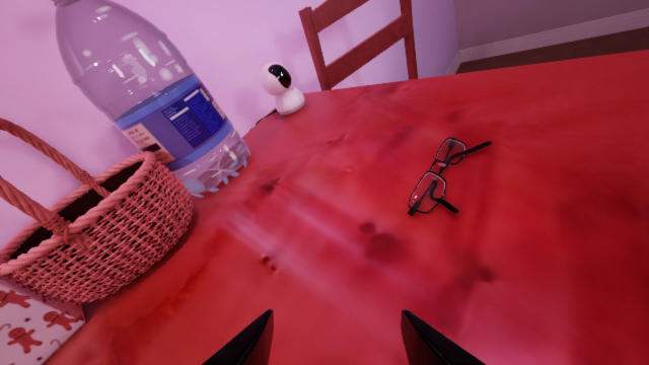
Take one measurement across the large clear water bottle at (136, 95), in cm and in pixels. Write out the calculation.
Physical span ~ 15.7 cm
Endpoints: (111, 122), (180, 52)
Apparent span = sqrt((180 - 111)**2 + (122 - 52)**2) = 98 px
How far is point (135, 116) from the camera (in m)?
0.404
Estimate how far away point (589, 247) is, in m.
0.186
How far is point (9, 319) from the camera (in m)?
0.319
